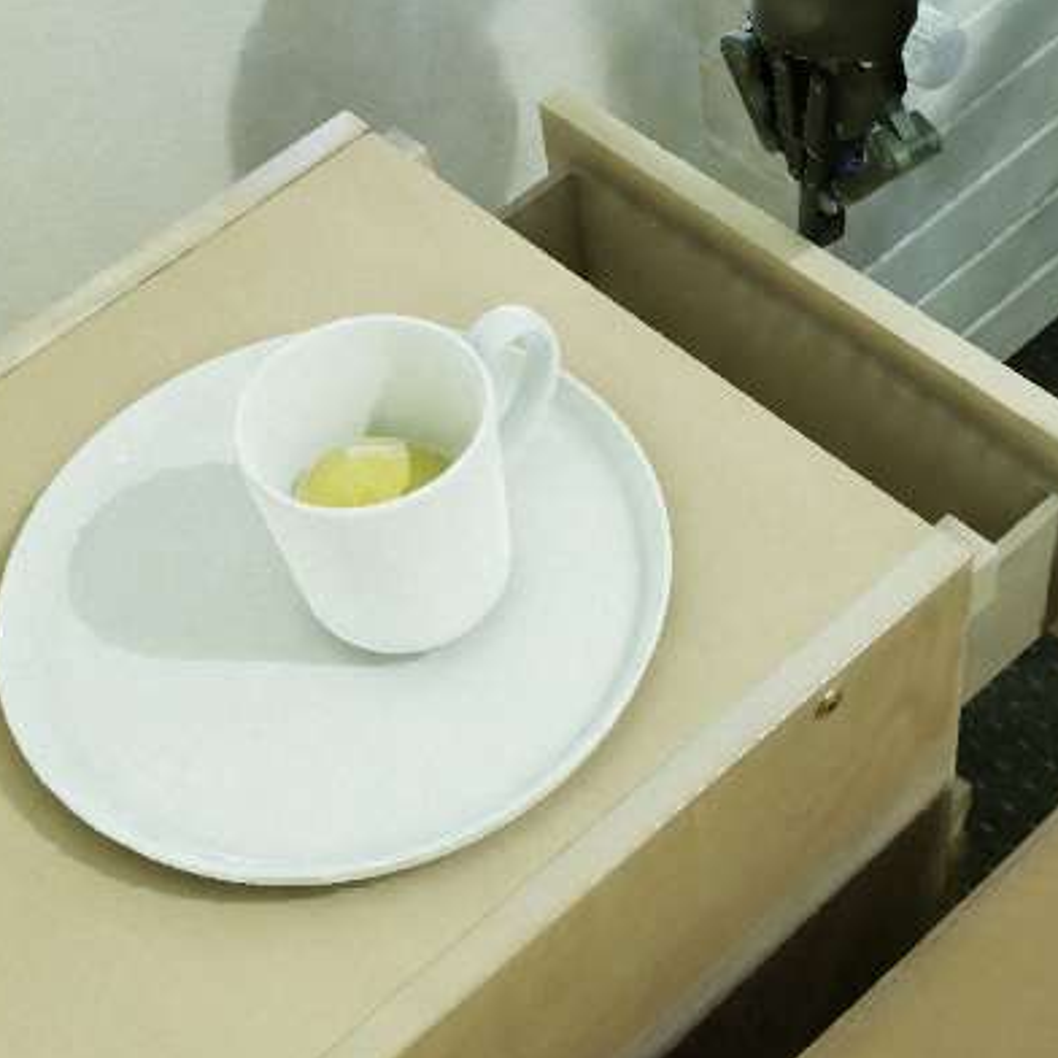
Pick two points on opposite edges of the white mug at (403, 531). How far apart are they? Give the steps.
Physical size ≈ 12.2 cm
Opposite edges: (388, 316), (412, 649)
Size in pixels = sqrt((412 - 388)^2 + (649 - 316)^2) = 334 px
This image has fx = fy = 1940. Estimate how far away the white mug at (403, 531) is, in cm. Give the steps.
Distance = focal length * physical size / size in pixels = 1940 * 12.2 / 334 = 70.9 cm
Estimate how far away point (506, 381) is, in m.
0.808
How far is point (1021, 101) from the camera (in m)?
1.318
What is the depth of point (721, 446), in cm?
78.8
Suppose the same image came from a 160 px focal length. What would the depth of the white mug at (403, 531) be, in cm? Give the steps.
Distance = focal length * physical size / size in pixels = 160 * 12.2 / 334 = 5.8 cm
